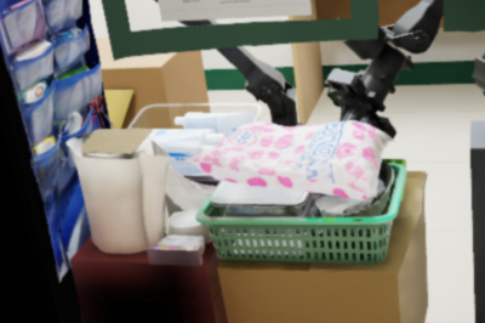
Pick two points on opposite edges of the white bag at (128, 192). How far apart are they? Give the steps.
Real span ≈ 14.3 cm
Opposite edges: (82, 194), (165, 192)
Span in pixels = √((165 − 82)² + (194 − 192)²) = 83 px
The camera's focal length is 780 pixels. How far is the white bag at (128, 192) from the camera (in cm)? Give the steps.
Distance from the camera = focal length × real span ÷ span in pixels = 780 × 14.3 ÷ 83 = 134.4 cm
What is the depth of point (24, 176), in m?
1.278
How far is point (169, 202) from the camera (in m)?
1.340
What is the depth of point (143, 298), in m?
1.298
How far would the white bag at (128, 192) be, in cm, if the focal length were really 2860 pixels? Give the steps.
Distance from the camera = focal length × real span ÷ span in pixels = 2860 × 14.3 ÷ 83 = 492.7 cm
